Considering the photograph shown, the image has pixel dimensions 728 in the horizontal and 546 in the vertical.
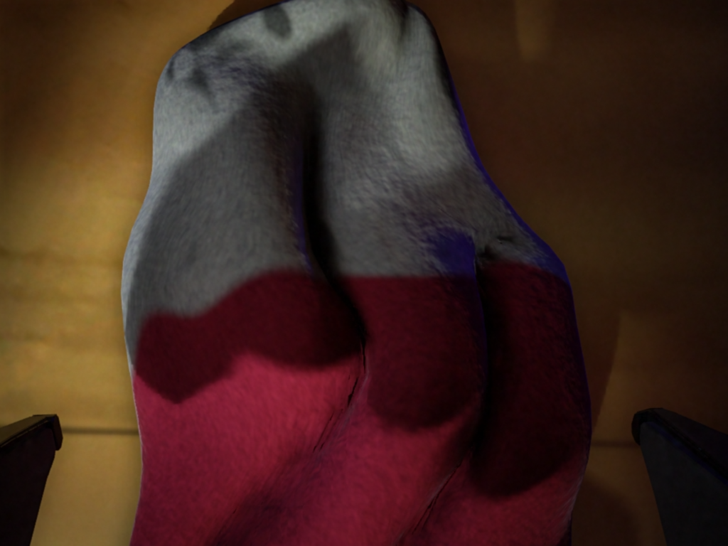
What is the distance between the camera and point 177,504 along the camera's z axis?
0.120 m

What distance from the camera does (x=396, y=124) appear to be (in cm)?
11.8

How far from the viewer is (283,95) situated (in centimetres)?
12.0

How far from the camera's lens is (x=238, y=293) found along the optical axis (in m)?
0.112

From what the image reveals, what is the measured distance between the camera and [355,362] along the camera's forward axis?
11.4 cm

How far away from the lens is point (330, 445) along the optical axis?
111 mm

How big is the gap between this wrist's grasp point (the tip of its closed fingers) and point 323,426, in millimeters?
7

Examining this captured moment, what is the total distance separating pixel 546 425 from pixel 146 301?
64mm

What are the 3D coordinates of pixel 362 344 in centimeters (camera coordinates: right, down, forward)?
(0.0, 1.1, 11.5)

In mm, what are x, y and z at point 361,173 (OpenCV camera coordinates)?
(0, -15, 115)

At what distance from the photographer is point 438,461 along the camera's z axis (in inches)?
4.18

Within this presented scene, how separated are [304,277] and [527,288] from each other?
34mm

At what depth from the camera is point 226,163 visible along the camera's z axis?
0.377 ft

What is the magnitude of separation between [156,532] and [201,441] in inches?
0.63

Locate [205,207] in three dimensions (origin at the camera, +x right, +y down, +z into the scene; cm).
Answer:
(-2.4, -1.0, 11.6)

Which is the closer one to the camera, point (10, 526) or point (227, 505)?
point (10, 526)

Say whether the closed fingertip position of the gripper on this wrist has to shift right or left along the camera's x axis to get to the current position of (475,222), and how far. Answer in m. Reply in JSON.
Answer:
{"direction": "right", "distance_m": 0.019}

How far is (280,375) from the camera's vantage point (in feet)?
0.366

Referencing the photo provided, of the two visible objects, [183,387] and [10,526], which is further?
[183,387]

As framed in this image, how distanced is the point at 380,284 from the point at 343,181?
0.017 meters

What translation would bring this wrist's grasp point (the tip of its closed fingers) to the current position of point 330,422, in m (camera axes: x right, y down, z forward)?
(-0.003, 0.001, 0.006)

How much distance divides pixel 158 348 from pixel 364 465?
3.8cm

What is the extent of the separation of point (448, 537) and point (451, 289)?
0.035 metres
